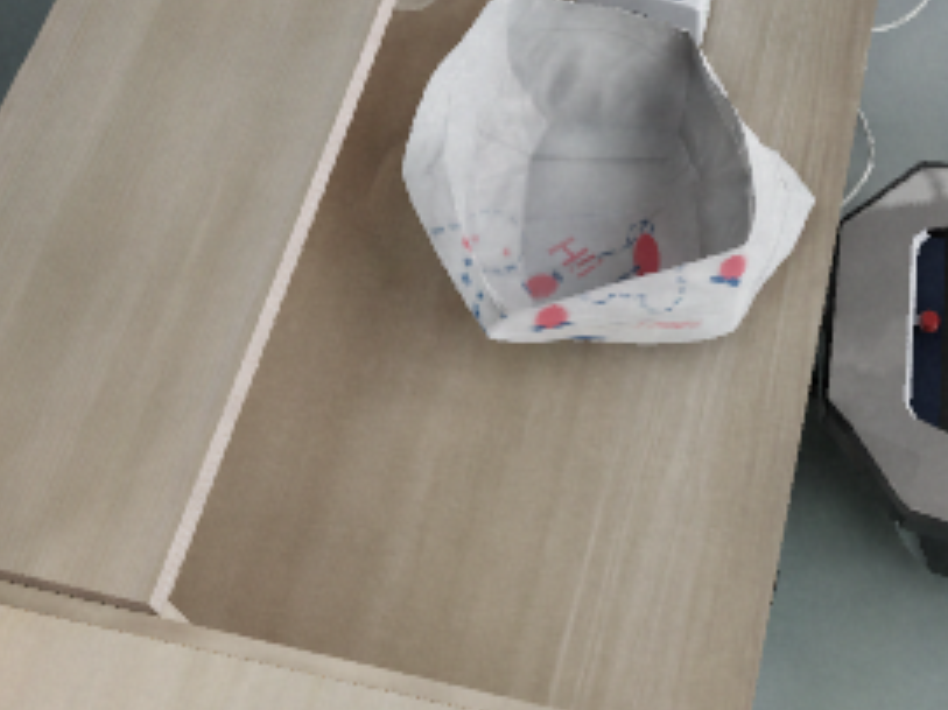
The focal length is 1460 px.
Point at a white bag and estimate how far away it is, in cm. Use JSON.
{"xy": [508, 148], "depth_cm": 117.5}
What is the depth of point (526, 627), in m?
1.005
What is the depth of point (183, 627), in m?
0.753
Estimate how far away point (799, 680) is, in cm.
172.1
